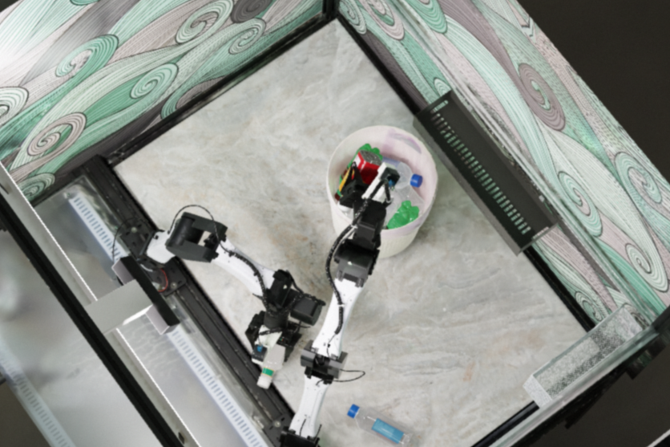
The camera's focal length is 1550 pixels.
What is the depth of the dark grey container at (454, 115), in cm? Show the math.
Physical span ≈ 12.1 cm
Edge pixels: (463, 188), (504, 155)
Span in the image = √((504 − 463)² + (188 − 155)²) = 53 px
Distance = focal length × physical span / span in the image = 1550 × 12.1 / 53 = 353.9 cm
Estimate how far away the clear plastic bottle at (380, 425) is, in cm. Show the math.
Physical span ≈ 14.2 cm
Edge pixels: (356, 412), (408, 441)
Span in the image = √((408 − 356)² + (441 − 412)²) = 60 px
Distance = focal length × physical span / span in the image = 1550 × 14.2 / 60 = 366.8 cm
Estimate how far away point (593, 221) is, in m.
3.428
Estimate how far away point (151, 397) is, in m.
2.861
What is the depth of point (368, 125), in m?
3.955
